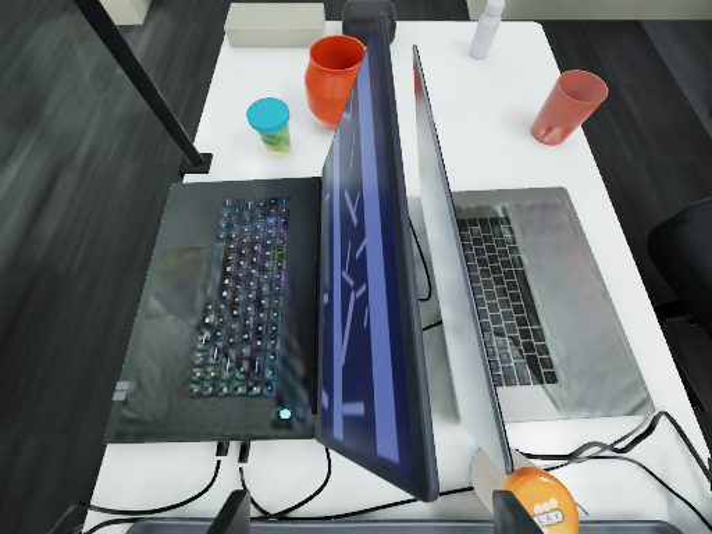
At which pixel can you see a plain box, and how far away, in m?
[277,34], 0.662 m

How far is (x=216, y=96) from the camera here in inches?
24.66

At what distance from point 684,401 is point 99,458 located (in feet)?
5.03

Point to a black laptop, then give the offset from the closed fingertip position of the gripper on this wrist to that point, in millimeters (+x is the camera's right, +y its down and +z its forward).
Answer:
[298,308], offset (-87, -31, 303)

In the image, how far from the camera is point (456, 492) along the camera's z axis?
0.36 metres

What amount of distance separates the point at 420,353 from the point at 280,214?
0.38 metres

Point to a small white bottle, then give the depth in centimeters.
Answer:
(487, 31), 61.7 centimeters

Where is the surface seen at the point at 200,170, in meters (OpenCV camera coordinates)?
(-0.282, -0.176, 0.541)

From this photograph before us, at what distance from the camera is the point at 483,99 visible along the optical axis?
623 millimetres

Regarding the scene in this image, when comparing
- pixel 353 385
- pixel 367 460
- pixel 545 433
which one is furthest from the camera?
pixel 545 433

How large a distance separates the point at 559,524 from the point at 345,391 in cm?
23.6

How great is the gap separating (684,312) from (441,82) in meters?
1.07

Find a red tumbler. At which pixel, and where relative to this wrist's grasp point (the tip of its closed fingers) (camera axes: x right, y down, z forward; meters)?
(563, 100), offset (0.341, -0.366, 0.377)

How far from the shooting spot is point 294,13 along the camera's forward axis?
0.67 m

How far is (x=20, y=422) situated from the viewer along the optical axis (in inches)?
41.86

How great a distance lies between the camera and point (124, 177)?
4.883 ft

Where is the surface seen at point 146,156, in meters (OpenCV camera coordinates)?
(-1.083, -0.572, 1.541)

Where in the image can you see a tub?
[271,142]

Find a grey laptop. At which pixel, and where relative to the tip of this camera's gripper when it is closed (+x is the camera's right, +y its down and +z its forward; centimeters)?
(497,255), offset (21.7, -10.8, 35.1)

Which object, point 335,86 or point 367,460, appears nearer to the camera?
point 367,460

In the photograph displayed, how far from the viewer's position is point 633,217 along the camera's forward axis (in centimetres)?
139.5

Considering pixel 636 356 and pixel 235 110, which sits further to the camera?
pixel 235 110

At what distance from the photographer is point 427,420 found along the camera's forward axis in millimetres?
151
